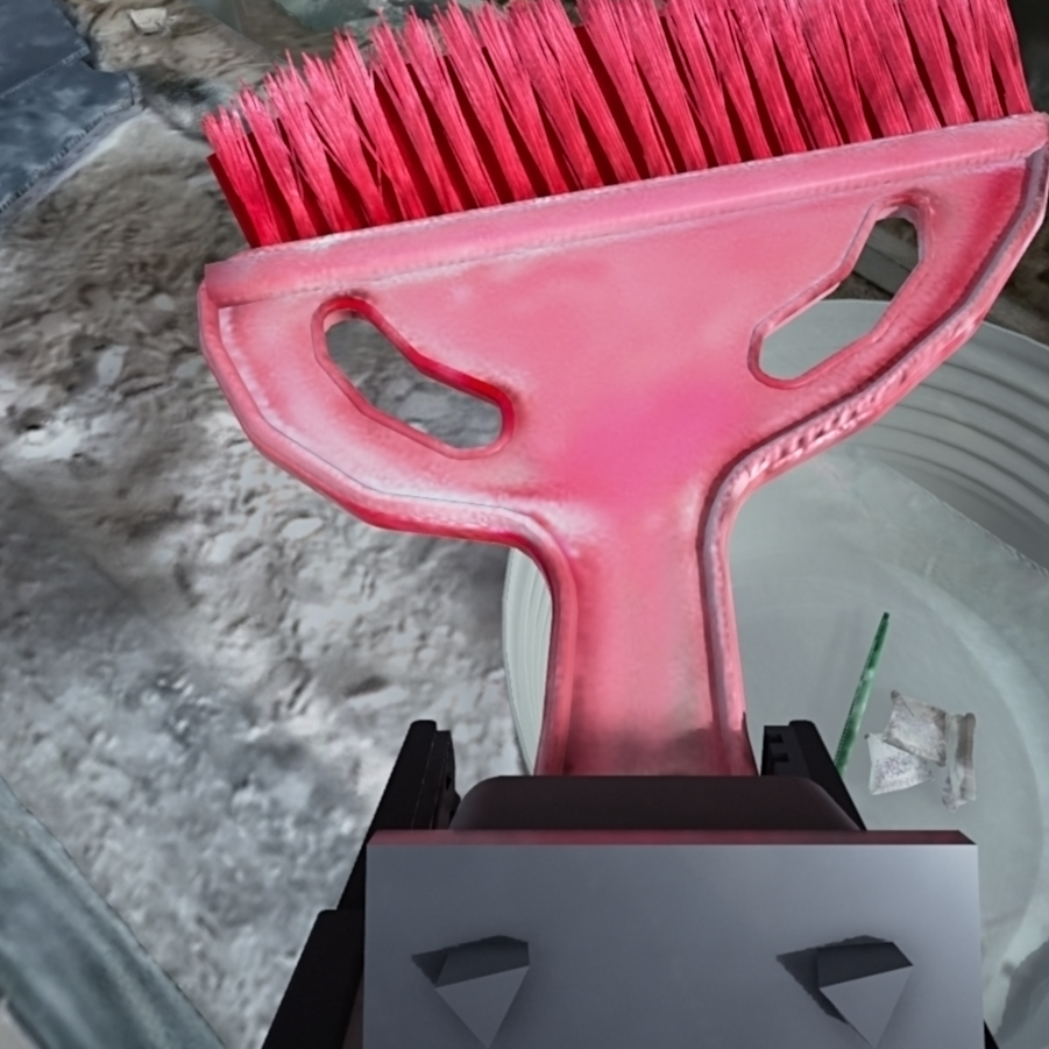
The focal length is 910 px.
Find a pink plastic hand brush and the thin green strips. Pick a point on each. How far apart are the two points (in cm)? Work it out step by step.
Pink plastic hand brush: pixel (644, 232), depth ≈ 17.8 cm
Thin green strips: pixel (851, 724), depth ≈ 30.9 cm
Difference across the image ≈ 15.7 cm
Depth difference = 30.9 - 17.8 = 13.1 cm
Total distance = sqrt(difference across the image^2 + depth difference^2) = sqrt(15.7^2 + 13.1^2) = 20.4 cm
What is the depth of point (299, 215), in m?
0.180
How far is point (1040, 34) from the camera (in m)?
1.159
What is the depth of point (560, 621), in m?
0.137
